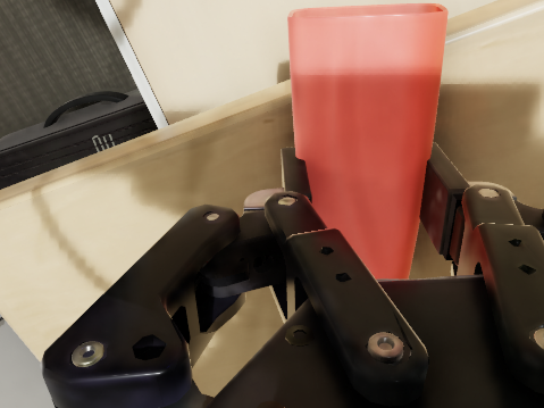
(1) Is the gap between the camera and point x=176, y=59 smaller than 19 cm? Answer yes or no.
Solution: No
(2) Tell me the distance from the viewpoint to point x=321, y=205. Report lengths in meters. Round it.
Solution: 0.16 m
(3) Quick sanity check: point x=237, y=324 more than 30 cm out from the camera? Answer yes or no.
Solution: No
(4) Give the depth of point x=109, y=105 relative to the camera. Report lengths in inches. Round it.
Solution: 35 in
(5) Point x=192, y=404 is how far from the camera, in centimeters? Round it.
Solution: 8 cm
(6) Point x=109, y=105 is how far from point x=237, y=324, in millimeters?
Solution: 763 mm
